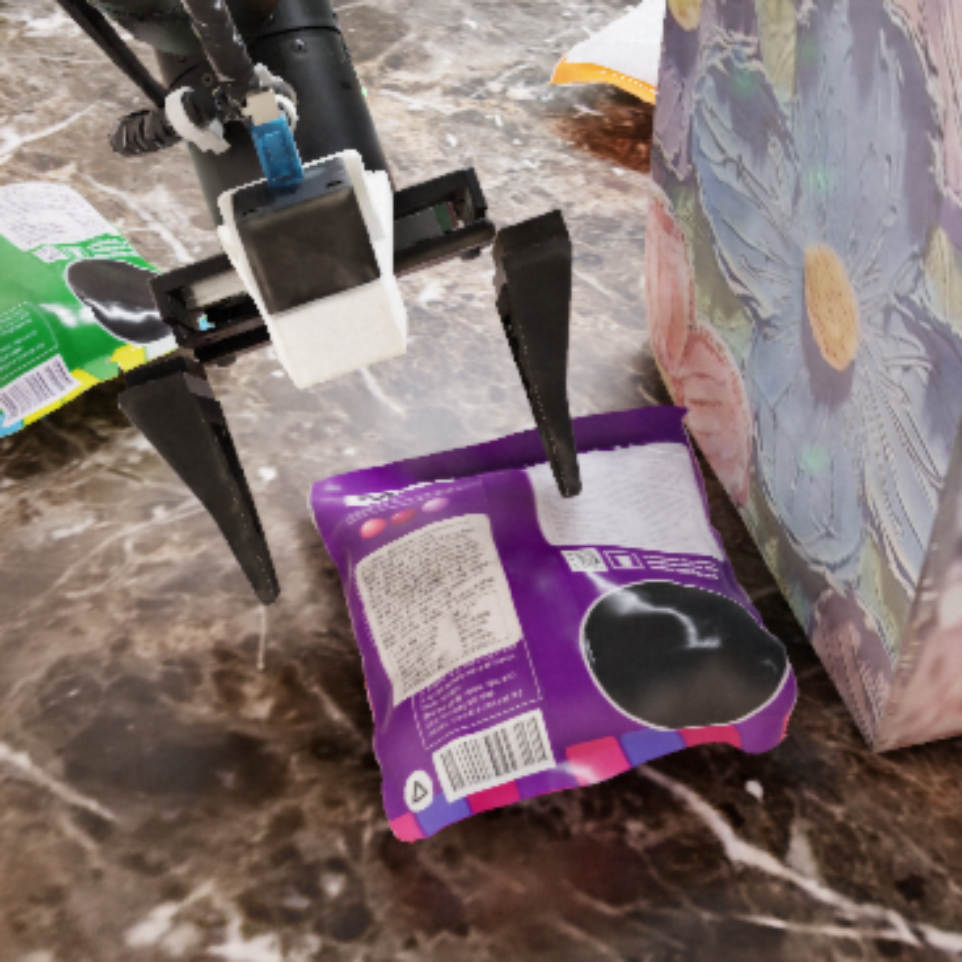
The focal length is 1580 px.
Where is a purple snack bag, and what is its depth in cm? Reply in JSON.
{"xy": [638, 627], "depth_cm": 45.4}
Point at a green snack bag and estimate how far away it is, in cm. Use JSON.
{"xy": [11, 307], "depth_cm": 57.8}
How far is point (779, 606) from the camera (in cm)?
51.1
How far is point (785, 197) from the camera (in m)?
0.457
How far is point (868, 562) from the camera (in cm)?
44.2
